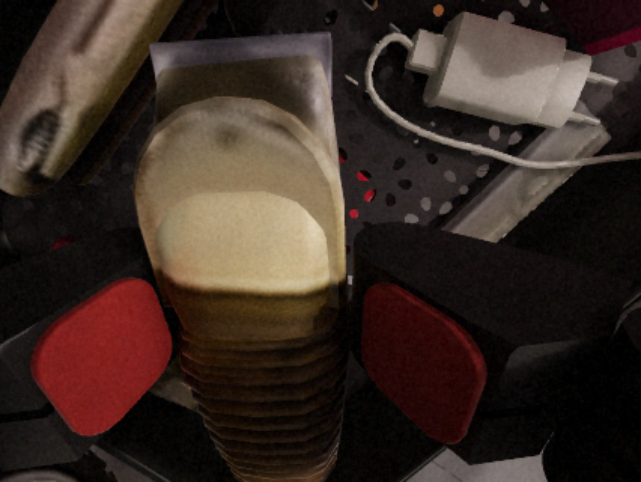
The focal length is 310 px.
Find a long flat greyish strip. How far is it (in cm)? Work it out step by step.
Pixel: (503, 196)
Edge pixels: (487, 173), (526, 216)
Apparent size = sqrt((526 - 487)**2 + (216 - 173)**2) = 58 px
True size ~ 3.2 cm
Depth = focal length * true size / apparent size = 310 * 3.2 / 58 = 17.1 cm
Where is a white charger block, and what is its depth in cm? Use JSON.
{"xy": [503, 64], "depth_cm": 13.7}
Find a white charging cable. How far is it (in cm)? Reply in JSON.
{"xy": [426, 59], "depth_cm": 14.2}
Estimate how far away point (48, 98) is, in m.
0.118
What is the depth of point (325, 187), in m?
0.067
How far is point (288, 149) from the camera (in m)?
0.065
